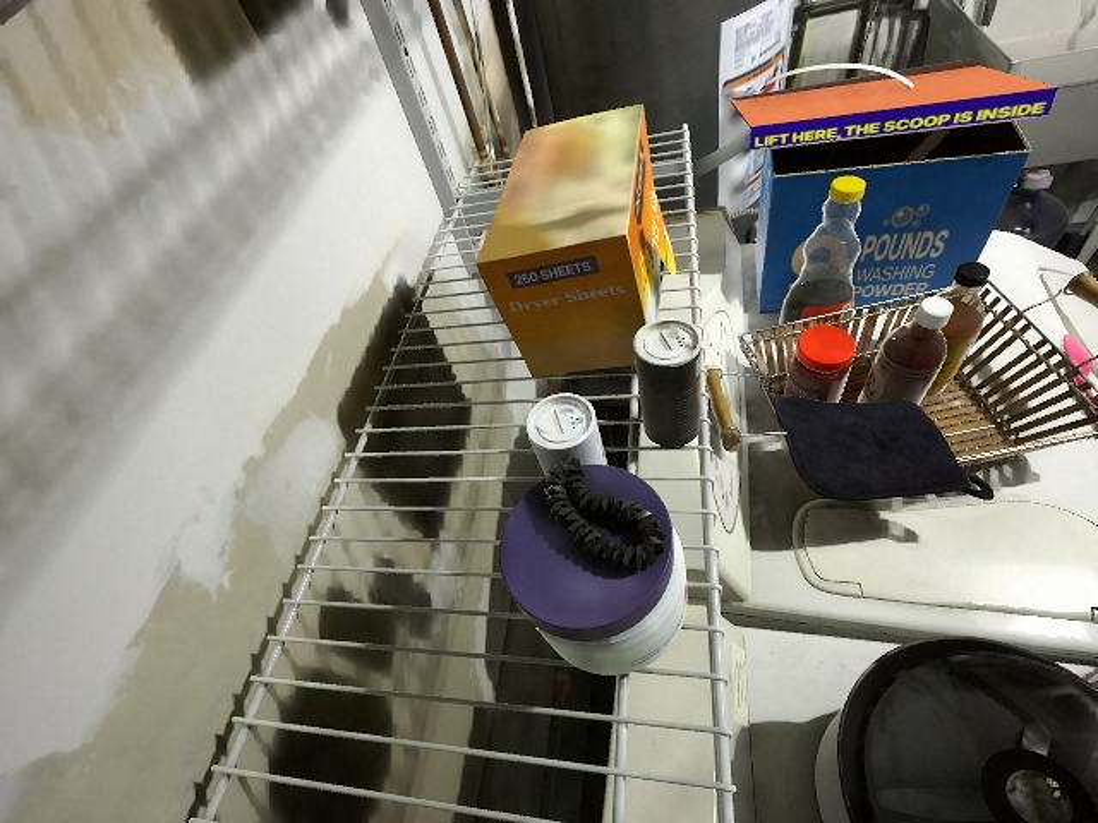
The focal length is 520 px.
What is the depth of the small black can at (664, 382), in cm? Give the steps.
Physical size: about 4.0 cm
Edges: (638, 382), (701, 382)
Size in pixels = 701 - 638 = 63 px
Distance = focal length * physical size / size in pixels = 520 * 4.0 / 63 = 33.0 cm
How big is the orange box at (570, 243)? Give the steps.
Physical size: about 21.2 cm
Edges: (547, 125), (596, 368)
Size in pixels = sqrt((596 - 547)^2 + (368 - 125)^2) = 248 px
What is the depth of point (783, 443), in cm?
70.8
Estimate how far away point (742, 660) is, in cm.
55.5
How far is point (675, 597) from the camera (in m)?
0.263
